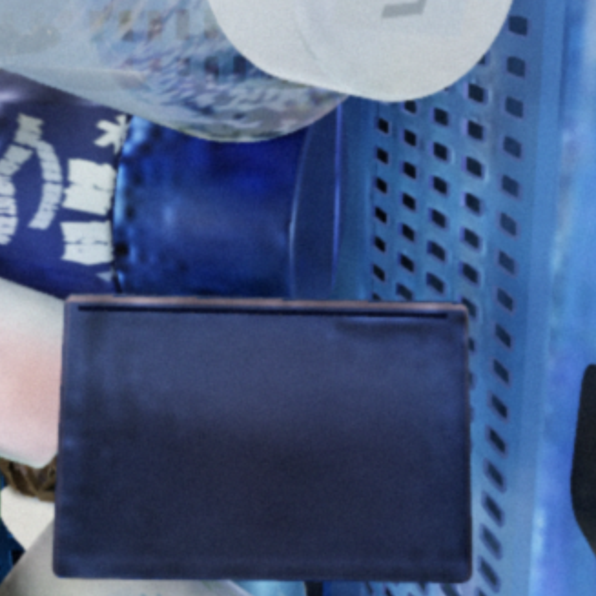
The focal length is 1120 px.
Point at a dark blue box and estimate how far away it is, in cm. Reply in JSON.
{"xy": [201, 434], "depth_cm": 14.5}
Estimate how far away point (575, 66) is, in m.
0.19
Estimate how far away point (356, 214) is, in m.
0.29
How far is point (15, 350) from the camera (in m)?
0.20
